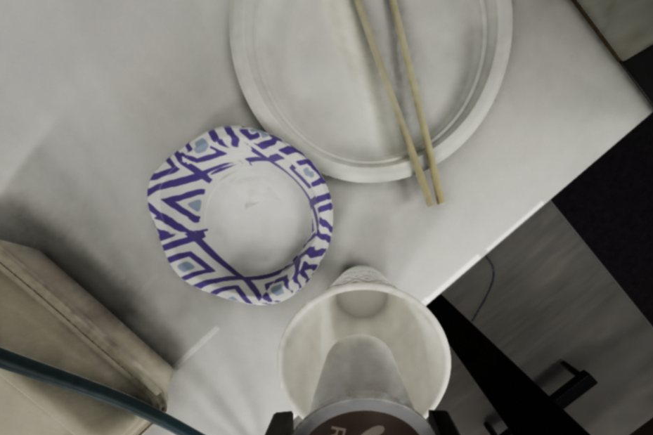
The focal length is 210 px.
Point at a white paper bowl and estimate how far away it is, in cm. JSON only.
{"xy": [223, 193], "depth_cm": 20.7}
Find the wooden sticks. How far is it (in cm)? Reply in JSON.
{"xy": [368, 35], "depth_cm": 17.6}
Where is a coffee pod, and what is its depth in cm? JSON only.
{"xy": [353, 424], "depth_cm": 6.7}
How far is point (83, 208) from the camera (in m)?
0.212
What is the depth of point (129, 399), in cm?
17.4
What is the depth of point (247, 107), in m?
0.198
